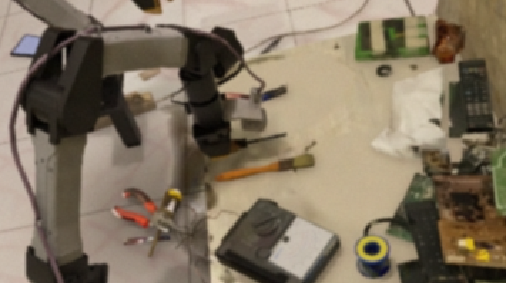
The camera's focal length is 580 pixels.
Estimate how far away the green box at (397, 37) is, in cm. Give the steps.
True size ~ 14.1 cm
Edges: (356, 41), (427, 35)
Apparent size = sqrt((427 - 356)**2 + (41 - 35)**2) = 71 px
Depth = focal length * true size / apparent size = 580 * 14.1 / 71 = 115.2 cm
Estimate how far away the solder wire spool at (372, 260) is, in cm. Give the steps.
True size ~ 6.7 cm
Edges: (370, 234), (374, 278)
Apparent size = sqrt((374 - 370)**2 + (278 - 234)**2) = 44 px
Depth = focal length * true size / apparent size = 580 * 6.7 / 44 = 88.3 cm
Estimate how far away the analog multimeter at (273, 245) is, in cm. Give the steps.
True size ~ 16.8 cm
Edges: (232, 224), (322, 271)
Apparent size = sqrt((322 - 232)**2 + (271 - 224)**2) = 102 px
Depth = focal length * true size / apparent size = 580 * 16.8 / 102 = 95.5 cm
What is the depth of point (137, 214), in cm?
129.2
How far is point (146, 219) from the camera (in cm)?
126.6
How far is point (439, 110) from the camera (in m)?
1.049
